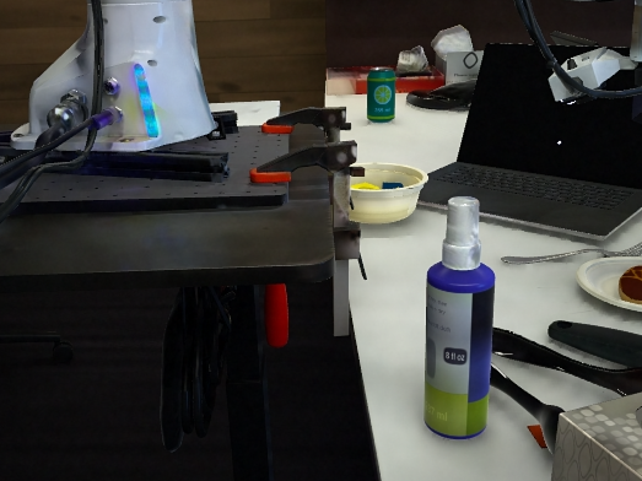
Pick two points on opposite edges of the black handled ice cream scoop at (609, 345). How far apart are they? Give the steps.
Real span ≈ 3.0 cm
Endpoints: (606, 359), (613, 328)
Apparent span = sqrt((613 - 606)^2 + (359 - 328)^2) = 32 px
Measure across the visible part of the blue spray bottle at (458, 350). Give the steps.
Real span ≈ 4.9 cm
Endpoints: (425, 349), (490, 351)
Apparent span = sqrt((490 - 425)^2 + (351 - 349)^2) = 65 px
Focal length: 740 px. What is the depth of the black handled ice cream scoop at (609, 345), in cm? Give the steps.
Depth = focal length * real span / apparent span = 740 * 3.0 / 32 = 69.4 cm
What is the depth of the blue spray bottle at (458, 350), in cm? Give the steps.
Depth = focal length * real span / apparent span = 740 * 4.9 / 65 = 55.8 cm
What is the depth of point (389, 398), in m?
0.646
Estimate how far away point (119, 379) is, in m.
2.133
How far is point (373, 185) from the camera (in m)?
1.134
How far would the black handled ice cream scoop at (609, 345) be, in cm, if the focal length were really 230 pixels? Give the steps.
Depth = focal length * real span / apparent span = 230 * 3.0 / 32 = 21.6 cm
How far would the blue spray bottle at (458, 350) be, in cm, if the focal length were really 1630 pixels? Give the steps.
Depth = focal length * real span / apparent span = 1630 * 4.9 / 65 = 122.9 cm
